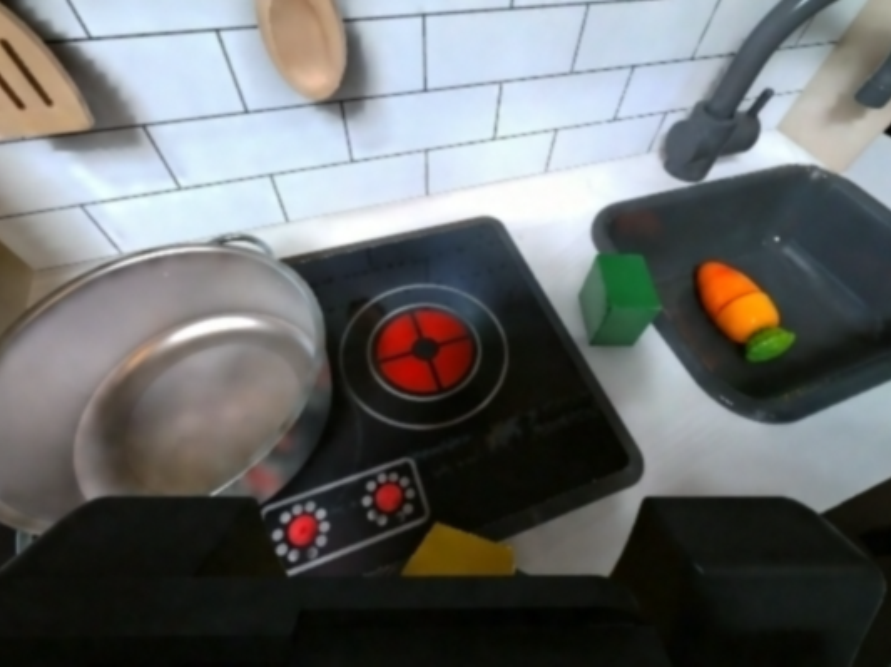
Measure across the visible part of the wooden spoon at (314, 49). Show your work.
Real size ≈ 3.6 cm
Opposite edges: (266, 49), (346, 49)
Size in pixels = 346 - 266 = 80 px
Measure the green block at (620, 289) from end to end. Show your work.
Real size ≈ 5.1 cm
Opposite edges: (620, 254), (620, 345)
Size in pixels = 345 - 254 = 91 px
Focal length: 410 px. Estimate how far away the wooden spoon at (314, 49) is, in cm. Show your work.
Depth = focal length × real size / size in pixels = 410 × 3.6 / 80 = 18.4 cm
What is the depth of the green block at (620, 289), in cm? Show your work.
Depth = focal length × real size / size in pixels = 410 × 5.1 / 91 = 23.0 cm
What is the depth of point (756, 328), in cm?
29.2
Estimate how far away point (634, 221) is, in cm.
31.1
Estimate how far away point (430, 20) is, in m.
0.214
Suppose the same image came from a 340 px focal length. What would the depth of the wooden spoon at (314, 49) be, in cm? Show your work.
Depth = focal length × real size / size in pixels = 340 × 3.6 / 80 = 15.3 cm
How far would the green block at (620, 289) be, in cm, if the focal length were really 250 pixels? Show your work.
Depth = focal length × real size / size in pixels = 250 × 5.1 / 91 = 14.0 cm
